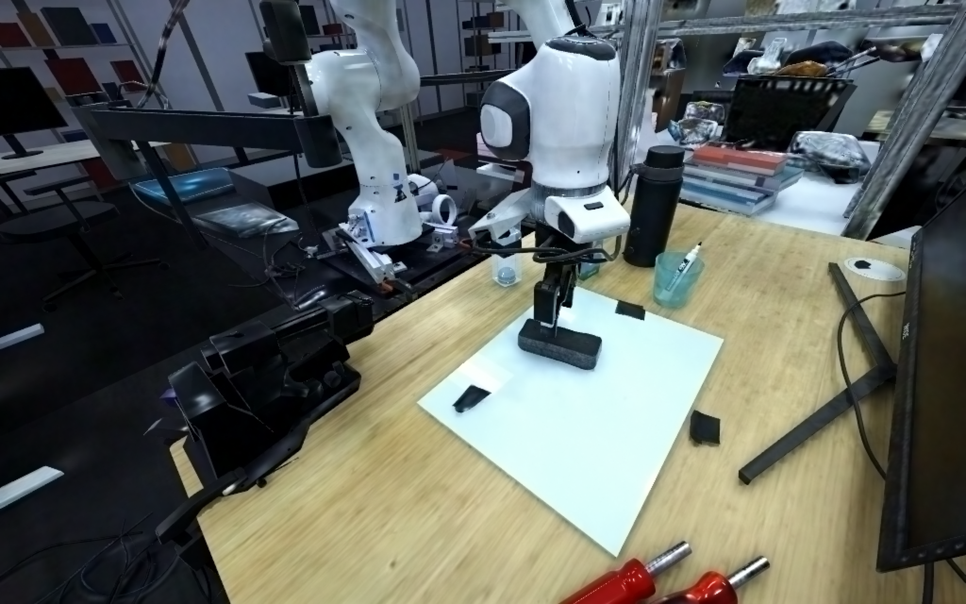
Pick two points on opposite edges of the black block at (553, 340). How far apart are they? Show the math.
Physical size ~ 12.7 cm
Opposite edges: (519, 330), (599, 355)
Apparent size = sqrt((599 - 519)**2 + (355 - 330)**2) = 84 px
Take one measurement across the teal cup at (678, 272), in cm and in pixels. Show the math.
Physical size ~ 10.5 cm
Opposite edges: (674, 308), (681, 252)
Apparent size = sqrt((681 - 674)**2 + (308 - 252)**2) = 56 px
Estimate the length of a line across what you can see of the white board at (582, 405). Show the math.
Physical size ~ 29.7 cm
Opposite edges: (475, 353), (670, 449)
Apparent size = sqrt((670 - 475)**2 + (449 - 353)**2) = 217 px
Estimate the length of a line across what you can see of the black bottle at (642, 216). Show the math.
Physical size ~ 20.3 cm
Opposite edges: (631, 264), (655, 167)
Apparent size = sqrt((655 - 631)**2 + (264 - 167)**2) = 100 px
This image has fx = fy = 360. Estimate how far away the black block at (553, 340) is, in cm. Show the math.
Depth = focal length * physical size / apparent size = 360 * 12.7 / 84 = 54.4 cm
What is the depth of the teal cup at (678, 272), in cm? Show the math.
Depth = focal length * physical size / apparent size = 360 * 10.5 / 56 = 67.5 cm
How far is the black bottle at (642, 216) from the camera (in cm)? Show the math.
Depth = focal length * physical size / apparent size = 360 * 20.3 / 100 = 73.1 cm
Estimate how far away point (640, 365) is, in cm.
55.0
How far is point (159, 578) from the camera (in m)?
1.018
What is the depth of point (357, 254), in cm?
91.5
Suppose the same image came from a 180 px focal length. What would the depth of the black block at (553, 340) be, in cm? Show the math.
Depth = focal length * physical size / apparent size = 180 * 12.7 / 84 = 27.2 cm
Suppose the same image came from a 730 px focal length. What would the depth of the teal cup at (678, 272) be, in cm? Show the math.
Depth = focal length * physical size / apparent size = 730 * 10.5 / 56 = 136.9 cm
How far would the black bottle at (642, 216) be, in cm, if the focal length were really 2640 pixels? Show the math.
Depth = focal length * physical size / apparent size = 2640 * 20.3 / 100 = 535.9 cm
